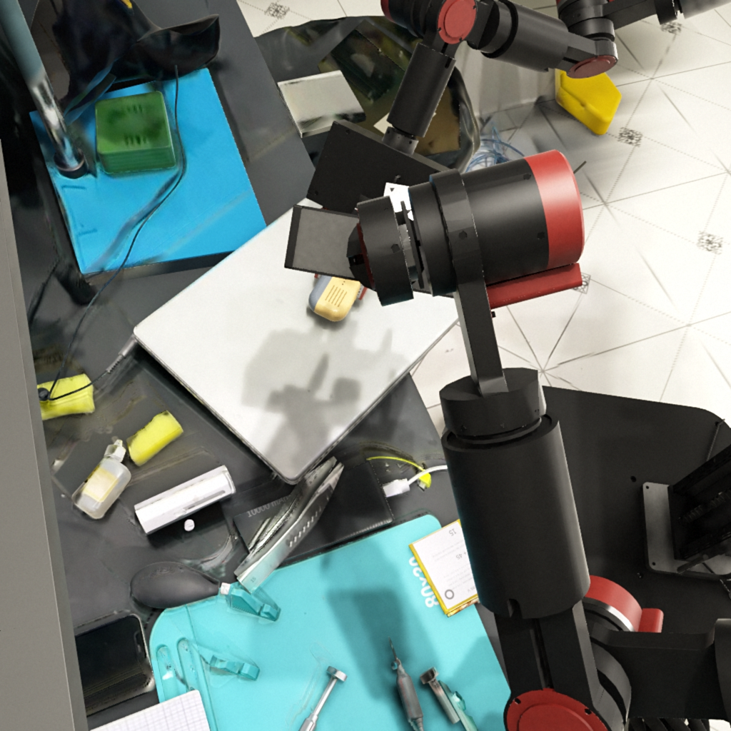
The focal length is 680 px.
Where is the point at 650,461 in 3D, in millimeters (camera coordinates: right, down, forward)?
(574, 193, 1374)

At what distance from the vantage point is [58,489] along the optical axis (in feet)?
2.357

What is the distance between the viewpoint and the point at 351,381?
77.5 cm

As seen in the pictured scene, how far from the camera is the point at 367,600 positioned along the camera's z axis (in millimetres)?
682

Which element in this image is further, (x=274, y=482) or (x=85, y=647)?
(x=274, y=482)

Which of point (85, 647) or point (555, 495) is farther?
point (85, 647)

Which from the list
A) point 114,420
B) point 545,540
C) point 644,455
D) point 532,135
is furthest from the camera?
point 532,135

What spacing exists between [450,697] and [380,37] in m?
1.349

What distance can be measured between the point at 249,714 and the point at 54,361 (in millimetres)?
444

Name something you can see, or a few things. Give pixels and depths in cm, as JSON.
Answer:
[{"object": "small translucent bottle", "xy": [98, 496], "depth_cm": 69.1}, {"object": "black air blower", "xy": [165, 590], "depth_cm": 63.9}, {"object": "green rectangular block", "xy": [125, 131], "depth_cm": 88.7}, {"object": "black power bank", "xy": [360, 492], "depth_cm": 72.7}]

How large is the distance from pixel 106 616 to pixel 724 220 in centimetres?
212.3

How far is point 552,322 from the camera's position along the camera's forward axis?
1.897m

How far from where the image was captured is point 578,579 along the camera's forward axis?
34.0 centimetres

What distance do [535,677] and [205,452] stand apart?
0.470 meters

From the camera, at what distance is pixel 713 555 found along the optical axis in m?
1.186

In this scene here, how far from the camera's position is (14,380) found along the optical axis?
32.0 cm

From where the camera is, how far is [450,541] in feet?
2.336

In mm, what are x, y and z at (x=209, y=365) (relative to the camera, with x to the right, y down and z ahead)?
(-173, 0, 756)
